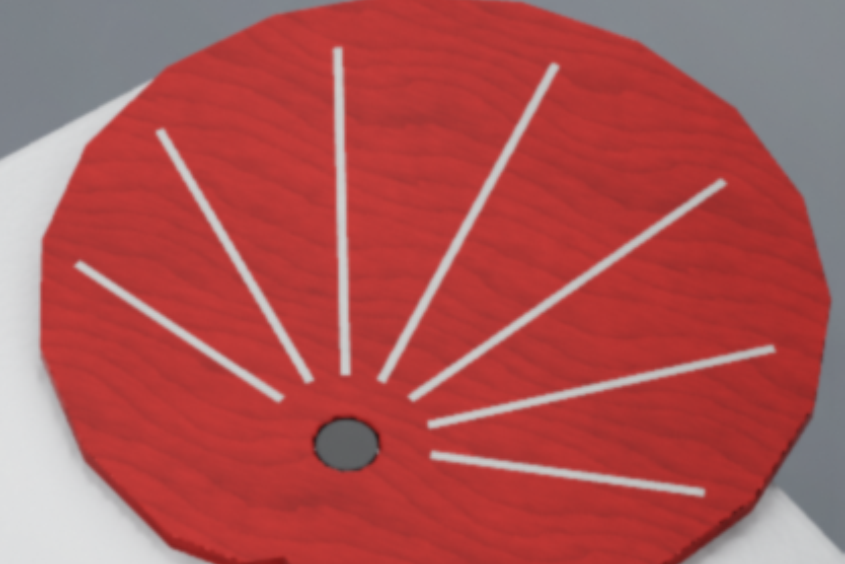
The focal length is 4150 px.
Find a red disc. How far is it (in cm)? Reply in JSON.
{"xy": [523, 384], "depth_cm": 89.1}
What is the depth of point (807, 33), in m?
2.000
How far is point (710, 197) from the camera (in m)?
0.925
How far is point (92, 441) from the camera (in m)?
0.880
